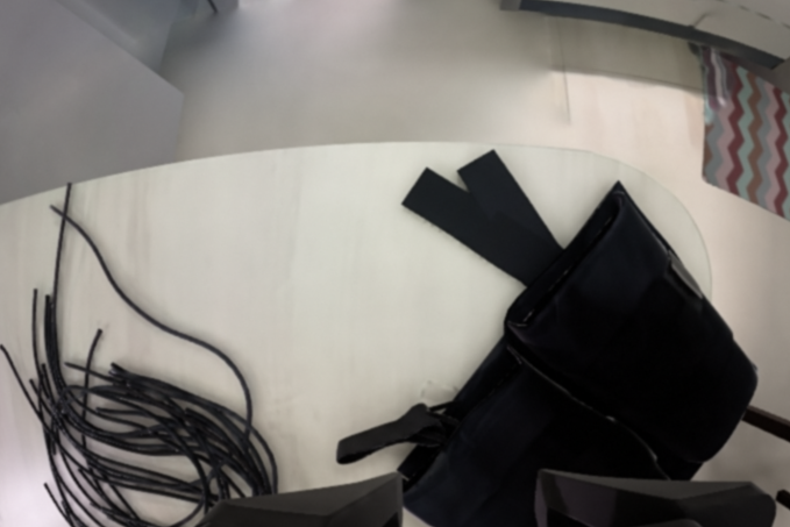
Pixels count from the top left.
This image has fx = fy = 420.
- in-plane offset from the gripper axis to the black bag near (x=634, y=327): 8.8 centimetres right, 4.2 centimetres up
- Vertical fingertip aim correction toward point (x=31, y=294) (wrist cam): up
- point (x=382, y=363) relative to gripper: 4.1 centimetres left, 1.8 centimetres up, 10.9 centimetres forward
